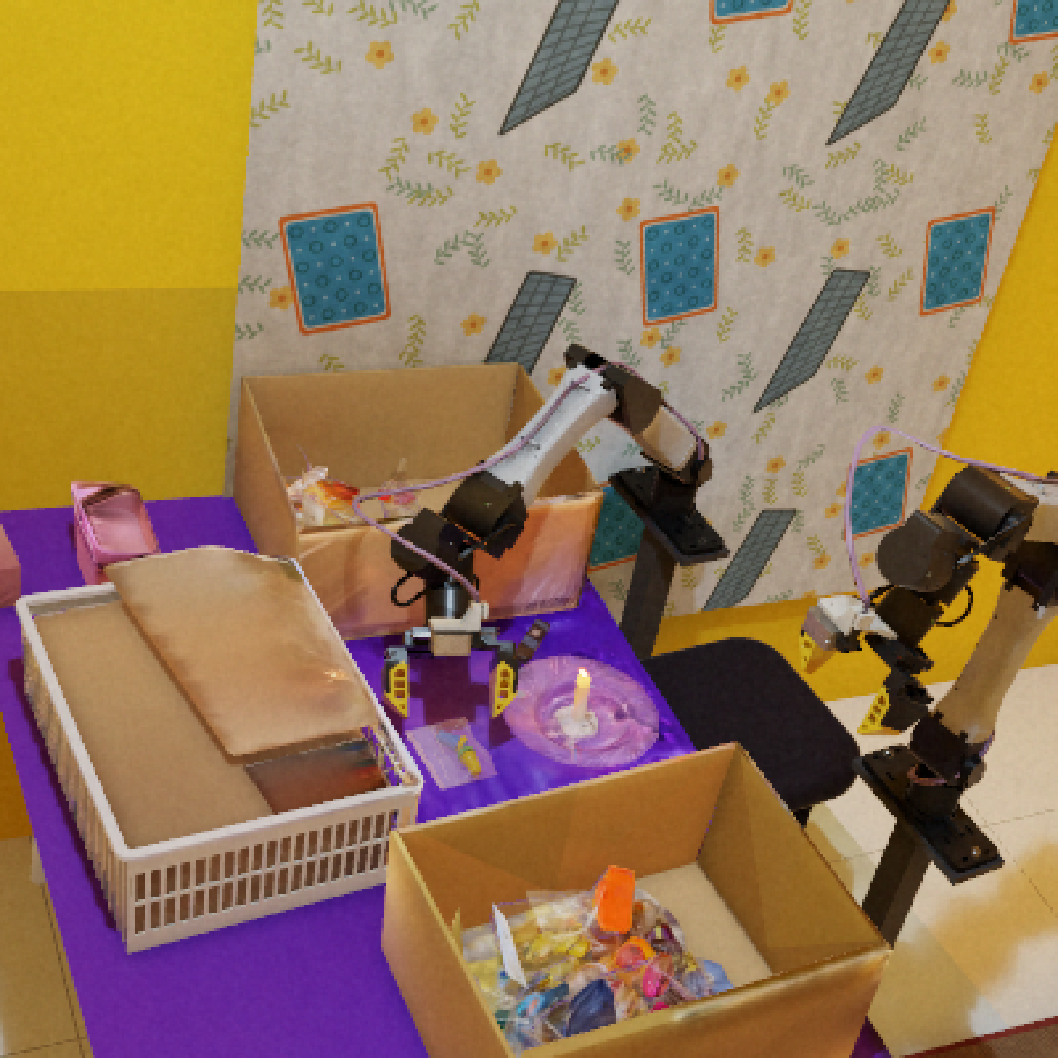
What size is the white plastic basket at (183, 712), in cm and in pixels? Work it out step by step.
True size ≈ 31.9 cm
Opposite edges: (63, 793), (364, 678)
Size in pixels = √((364 - 63)² + (793 - 678)²) = 322 px
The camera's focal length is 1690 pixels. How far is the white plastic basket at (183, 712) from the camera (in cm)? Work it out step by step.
Distance from the camera = focal length · true size / size in pixels = 1690 · 31.9 / 322 = 167.4 cm
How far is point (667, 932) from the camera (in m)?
1.77
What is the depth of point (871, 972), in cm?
163.7
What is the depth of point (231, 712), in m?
1.73
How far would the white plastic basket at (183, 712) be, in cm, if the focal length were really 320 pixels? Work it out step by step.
Distance from the camera = focal length · true size / size in pixels = 320 · 31.9 / 322 = 31.7 cm
